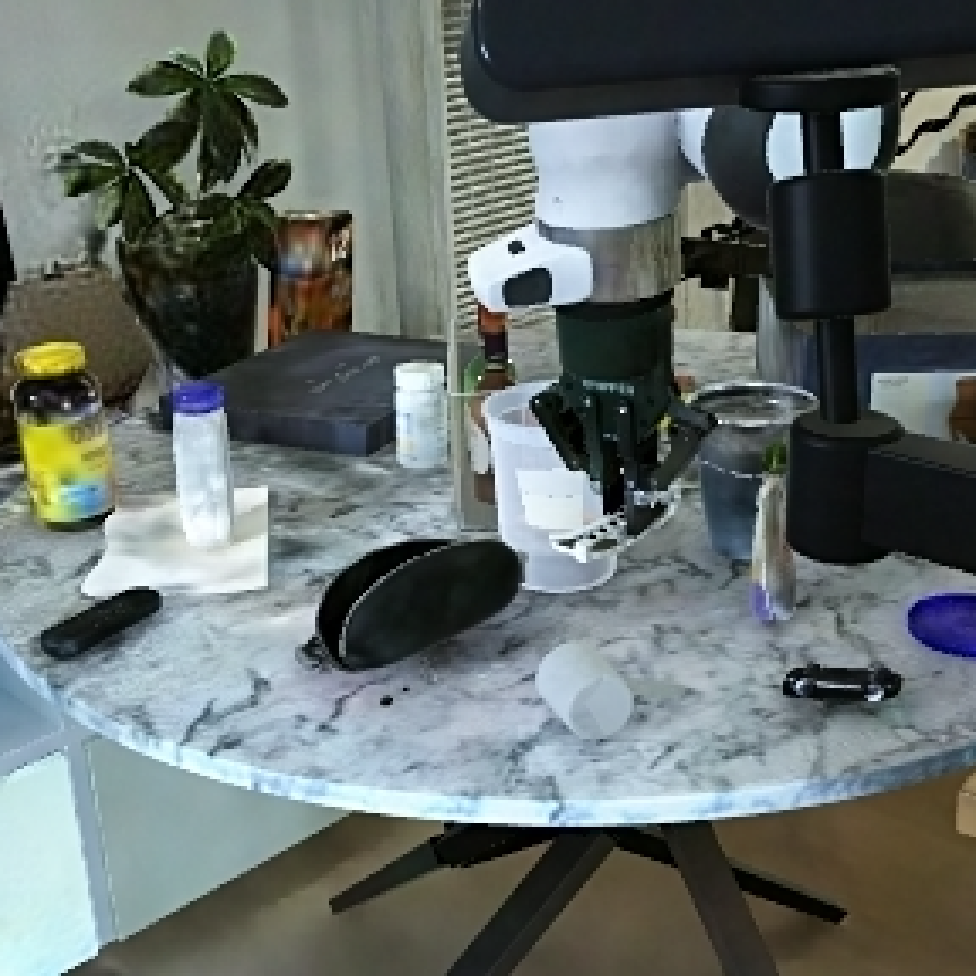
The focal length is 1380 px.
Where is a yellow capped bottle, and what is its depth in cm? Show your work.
Location: (69, 503)
Edge pixels: (53, 376), (79, 531)
Apparent size = √((79 − 53)² + (531 − 376)²) = 157 px
True size ≈ 14.2 cm
Distance from the camera = focal length × true size ÷ apparent size = 1380 × 14.2 ÷ 157 = 124.8 cm
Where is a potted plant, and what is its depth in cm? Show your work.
Location: (188, 249)
Edge pixels: (139, 70), (257, 315)
Apparent size = √((257 − 139)² + (315 − 70)²) = 272 px
True size ≈ 33.8 cm
Distance from the camera = focal length × true size ÷ apparent size = 1380 × 33.8 ÷ 272 = 171.5 cm
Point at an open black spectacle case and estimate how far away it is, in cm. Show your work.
Location: (415, 615)
Edge pixels: (295, 652), (509, 545)
Apparent size = √((509 − 295)² + (652 − 545)²) = 239 px
True size ≈ 17.0 cm
Distance from the camera = focal length × true size ÷ apparent size = 1380 × 17.0 ÷ 239 = 98.2 cm
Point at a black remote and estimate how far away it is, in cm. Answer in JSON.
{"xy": [113, 615], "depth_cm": 104.9}
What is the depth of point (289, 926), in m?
1.837
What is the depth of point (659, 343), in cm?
86.3
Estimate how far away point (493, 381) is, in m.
1.197
